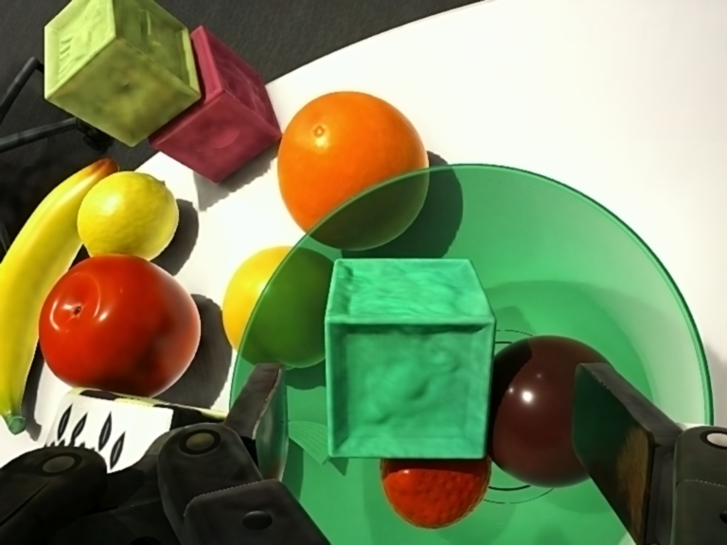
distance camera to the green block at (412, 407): 20 cm
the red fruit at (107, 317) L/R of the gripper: left
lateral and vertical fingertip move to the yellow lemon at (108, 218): left: 16 cm and up: 2 cm
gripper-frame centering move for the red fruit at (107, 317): left: 13 cm and down: 2 cm
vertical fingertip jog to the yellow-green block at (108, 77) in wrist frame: up: 9 cm
